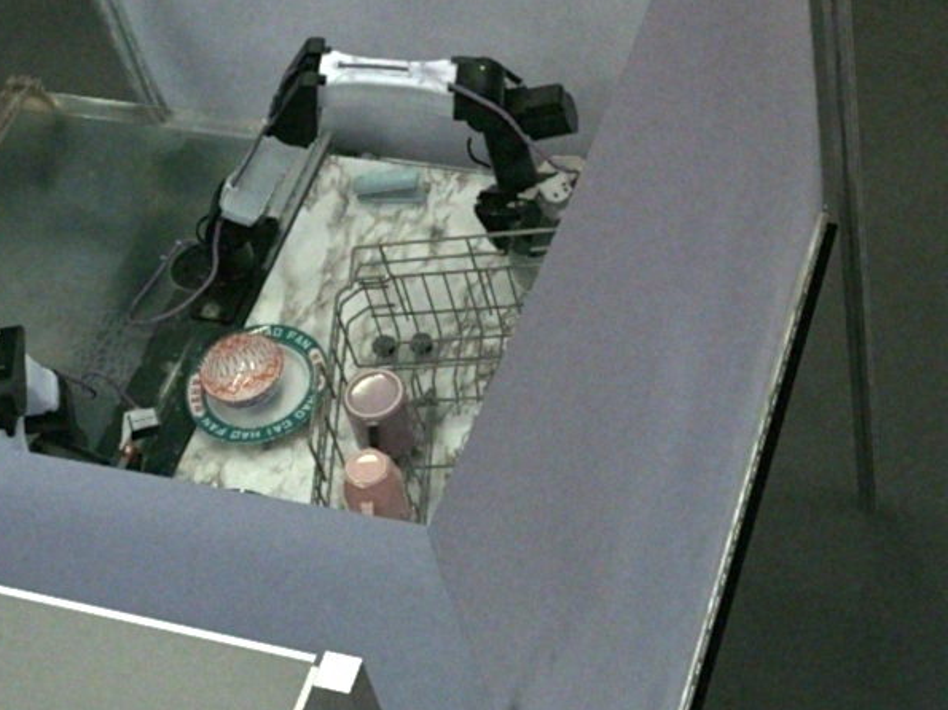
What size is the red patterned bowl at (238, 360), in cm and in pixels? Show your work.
Physical size ≈ 11.4 cm
Edge pixels: (199, 370), (281, 370)
Apparent size = 281 − 199 = 82 px
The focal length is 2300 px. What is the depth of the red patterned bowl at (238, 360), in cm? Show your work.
Depth = focal length × physical size / apparent size = 2300 × 11.4 / 82 = 319.8 cm
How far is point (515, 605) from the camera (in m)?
2.107
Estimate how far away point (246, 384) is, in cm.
320.1
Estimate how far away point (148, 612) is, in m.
2.176
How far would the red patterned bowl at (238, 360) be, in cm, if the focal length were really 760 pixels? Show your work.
Depth = focal length × physical size / apparent size = 760 × 11.4 / 82 = 105.7 cm
